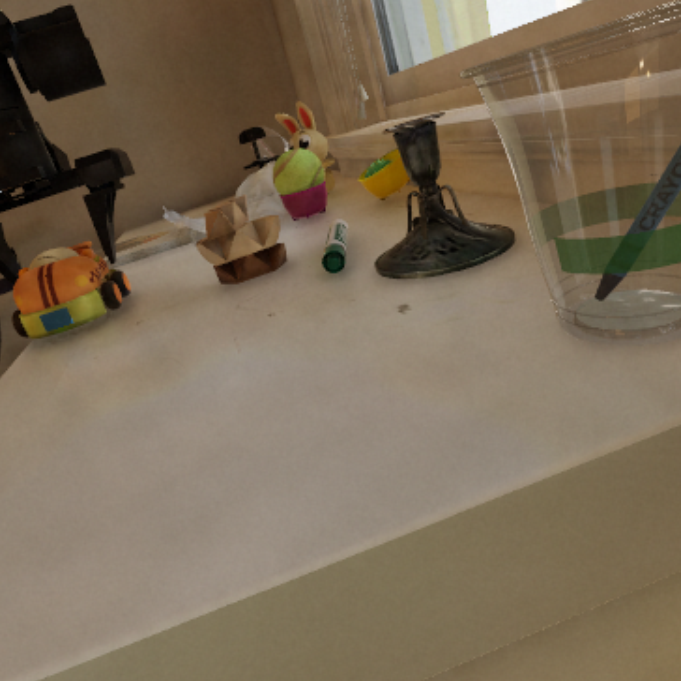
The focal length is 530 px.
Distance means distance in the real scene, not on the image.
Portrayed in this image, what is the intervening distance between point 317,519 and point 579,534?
0.265 ft

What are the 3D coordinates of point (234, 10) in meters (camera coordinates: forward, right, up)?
(1.087, -0.230, 0.708)

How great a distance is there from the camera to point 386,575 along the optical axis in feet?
0.526

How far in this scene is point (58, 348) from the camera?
42.1cm

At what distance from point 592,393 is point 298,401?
0.114 meters

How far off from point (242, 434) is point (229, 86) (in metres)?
1.108

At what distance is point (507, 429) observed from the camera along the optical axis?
184mm

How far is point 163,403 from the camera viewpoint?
0.272 m

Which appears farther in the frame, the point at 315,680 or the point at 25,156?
the point at 25,156

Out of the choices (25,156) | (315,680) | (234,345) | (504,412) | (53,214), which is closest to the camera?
(315,680)

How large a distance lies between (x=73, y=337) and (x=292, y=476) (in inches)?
13.15

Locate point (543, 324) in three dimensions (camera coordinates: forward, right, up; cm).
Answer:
(24.4, 8.7, 0.8)

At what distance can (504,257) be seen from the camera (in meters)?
0.335

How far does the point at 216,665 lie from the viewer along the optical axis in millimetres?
155

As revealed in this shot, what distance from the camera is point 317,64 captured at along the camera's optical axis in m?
0.833

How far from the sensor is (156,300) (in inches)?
18.95

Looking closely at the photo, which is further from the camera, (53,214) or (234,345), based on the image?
(53,214)
